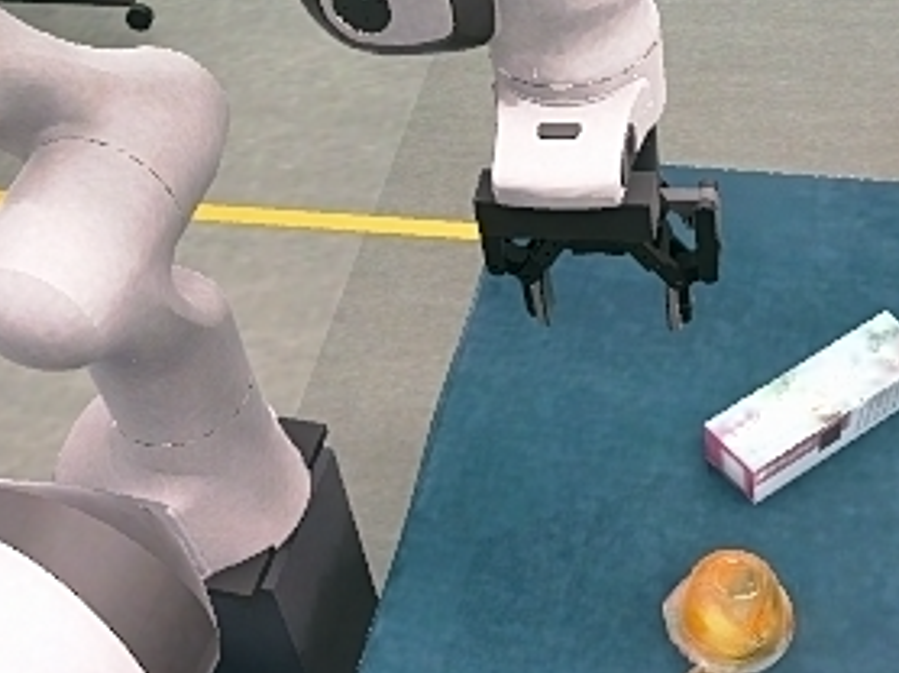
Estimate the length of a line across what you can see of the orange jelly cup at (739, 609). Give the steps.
Actual span ~ 8.7 cm
Edge pixels: (690, 659), (774, 576)
Apparent span = sqrt((774 - 690)**2 + (659 - 576)**2) = 118 px
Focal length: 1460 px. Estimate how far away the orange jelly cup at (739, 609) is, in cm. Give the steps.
Distance from the camera = focal length * actual span / apparent span = 1460 * 8.7 / 118 = 107.6 cm
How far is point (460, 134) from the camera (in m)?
2.663
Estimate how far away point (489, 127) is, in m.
2.665
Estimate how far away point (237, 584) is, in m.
1.127
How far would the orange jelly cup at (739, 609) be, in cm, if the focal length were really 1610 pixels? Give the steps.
Distance from the camera = focal length * actual span / apparent span = 1610 * 8.7 / 118 = 118.7 cm
